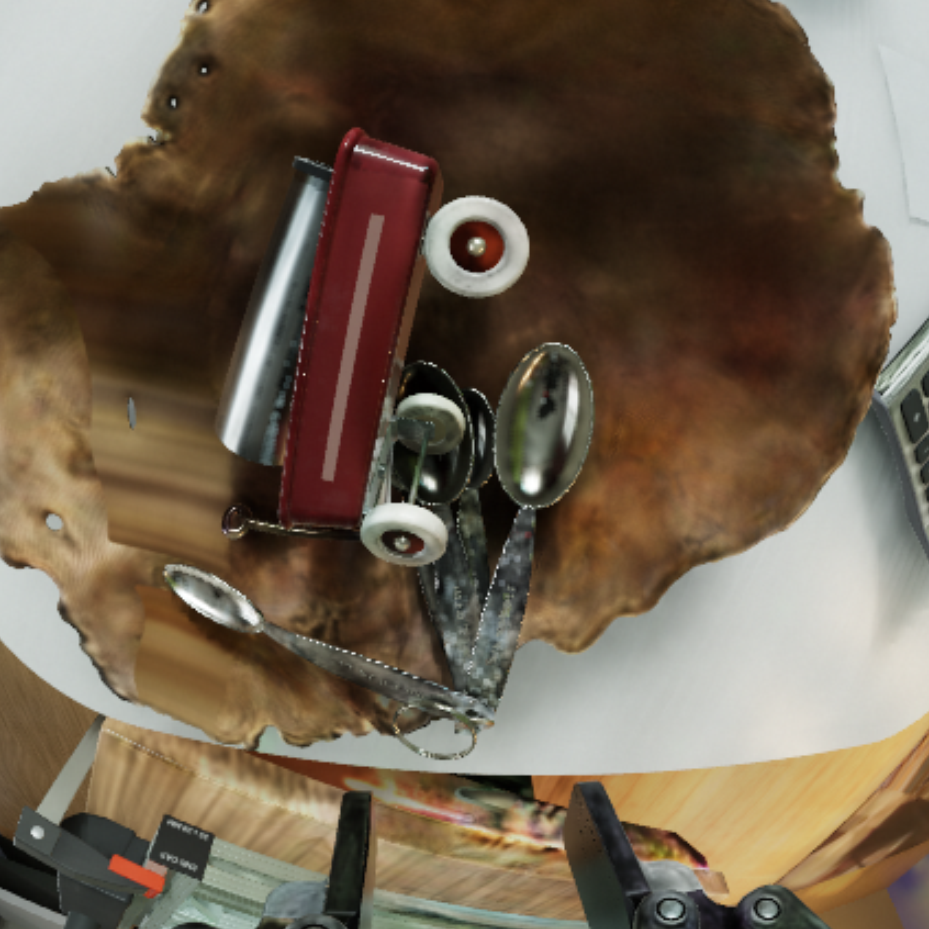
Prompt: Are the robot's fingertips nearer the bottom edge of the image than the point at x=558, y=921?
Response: No.

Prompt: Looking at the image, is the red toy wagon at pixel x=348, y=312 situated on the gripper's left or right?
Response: left

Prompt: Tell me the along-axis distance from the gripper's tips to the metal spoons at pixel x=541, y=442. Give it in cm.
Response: About 7.2 cm along the axis.

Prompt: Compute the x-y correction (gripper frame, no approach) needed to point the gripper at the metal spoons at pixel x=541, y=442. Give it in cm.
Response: The gripper should go 2.7 cm right and 8.1 cm up.

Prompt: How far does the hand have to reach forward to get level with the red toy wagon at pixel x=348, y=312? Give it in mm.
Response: It's 17 mm.

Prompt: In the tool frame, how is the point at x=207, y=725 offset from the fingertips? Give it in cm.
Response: In the end effector's own frame, reaching the point at x=207, y=725 takes a move of 9.8 cm left, 3.2 cm down and 7.3 cm forward.

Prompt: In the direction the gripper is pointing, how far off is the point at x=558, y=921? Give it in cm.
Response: About 18.4 cm, forward only.

